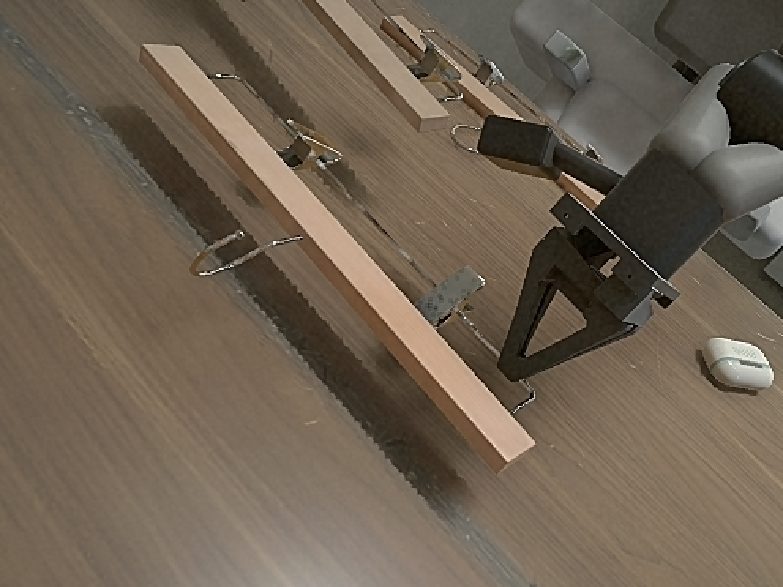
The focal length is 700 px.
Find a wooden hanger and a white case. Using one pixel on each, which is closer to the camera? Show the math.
Wooden hanger: at (374, 56), depth: about 50.4 cm
White case: at (733, 370), depth: about 56.7 cm
Comparison: 50.4 < 56.7
Closer: wooden hanger
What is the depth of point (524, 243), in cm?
59.5
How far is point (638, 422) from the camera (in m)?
0.508
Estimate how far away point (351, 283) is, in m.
0.393
